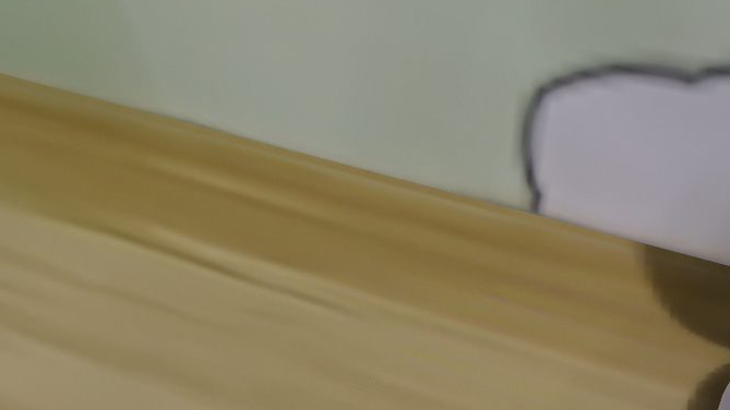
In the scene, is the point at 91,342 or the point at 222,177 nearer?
the point at 91,342

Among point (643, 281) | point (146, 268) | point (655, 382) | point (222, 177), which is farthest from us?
point (222, 177)

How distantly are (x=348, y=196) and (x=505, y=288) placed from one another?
84 mm

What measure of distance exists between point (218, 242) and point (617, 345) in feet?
0.566

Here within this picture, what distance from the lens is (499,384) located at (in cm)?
29.8

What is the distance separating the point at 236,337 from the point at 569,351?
132mm

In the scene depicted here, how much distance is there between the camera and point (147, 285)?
1.115 feet

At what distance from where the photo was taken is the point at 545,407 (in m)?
0.291

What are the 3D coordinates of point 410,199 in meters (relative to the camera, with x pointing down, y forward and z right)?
(-0.003, 0.355, 0.021)

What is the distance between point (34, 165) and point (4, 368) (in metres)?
0.109

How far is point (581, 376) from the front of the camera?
11.69 inches

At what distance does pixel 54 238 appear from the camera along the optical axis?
360 millimetres

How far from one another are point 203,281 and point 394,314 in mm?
83

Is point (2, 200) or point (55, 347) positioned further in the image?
point (2, 200)

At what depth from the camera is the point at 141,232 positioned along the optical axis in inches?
14.06

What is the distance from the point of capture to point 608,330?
0.307 metres

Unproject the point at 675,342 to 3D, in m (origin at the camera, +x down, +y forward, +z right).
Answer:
(0.053, 0.302, 0.120)

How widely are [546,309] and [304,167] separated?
130 mm

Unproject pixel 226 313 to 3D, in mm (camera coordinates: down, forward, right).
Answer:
(45, 328, -57)

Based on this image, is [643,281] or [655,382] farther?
[643,281]

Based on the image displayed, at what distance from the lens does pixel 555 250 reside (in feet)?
1.090

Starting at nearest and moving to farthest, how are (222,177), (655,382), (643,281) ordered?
(655,382) < (643,281) < (222,177)

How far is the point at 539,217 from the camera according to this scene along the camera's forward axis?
34.3 centimetres
